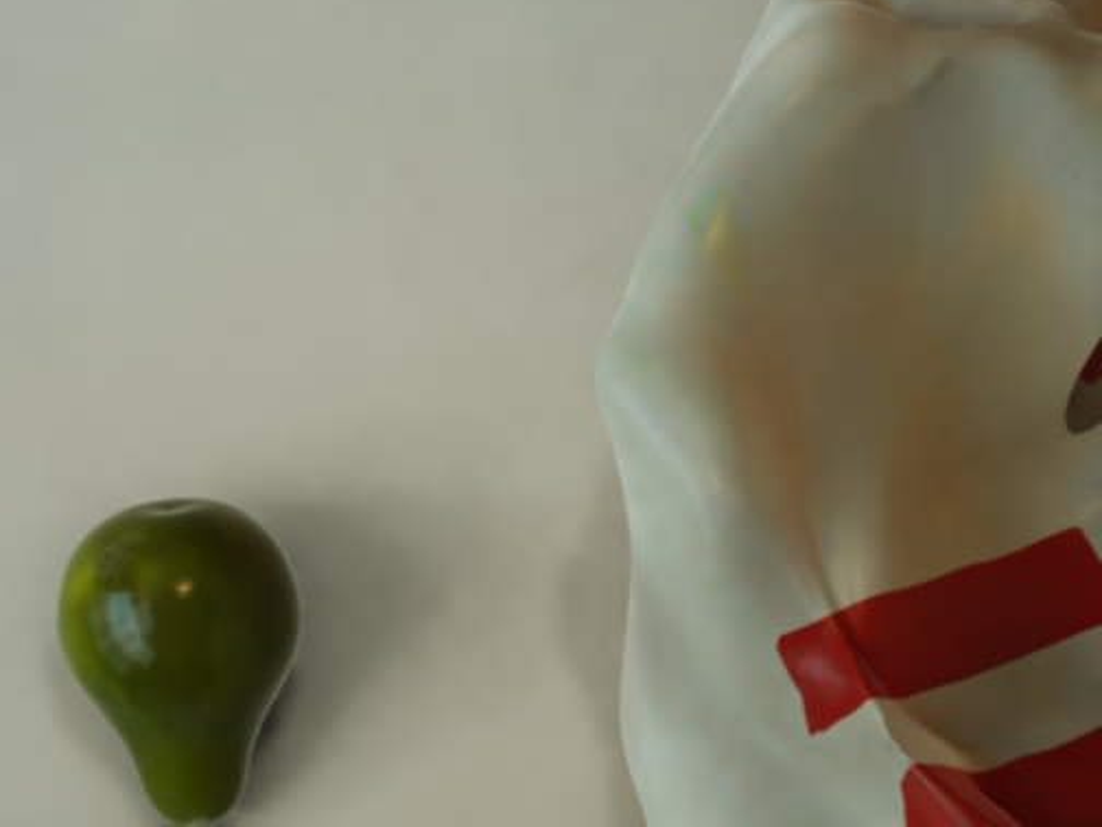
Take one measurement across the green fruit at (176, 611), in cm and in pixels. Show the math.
Physical size ≈ 6.8 cm
Edge pixels: (115, 513), (255, 739)
Size in pixels = sqrt((255 - 115)^2 + (739 - 513)^2) = 266 px
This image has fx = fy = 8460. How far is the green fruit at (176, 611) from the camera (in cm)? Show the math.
Distance = focal length * physical size / size in pixels = 8460 * 6.8 / 266 = 216.3 cm
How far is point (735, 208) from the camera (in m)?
2.08
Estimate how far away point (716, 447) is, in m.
2.05
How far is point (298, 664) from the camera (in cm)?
220.5
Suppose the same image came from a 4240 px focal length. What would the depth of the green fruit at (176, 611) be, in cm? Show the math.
Distance = focal length * physical size / size in pixels = 4240 * 6.8 / 266 = 108.4 cm
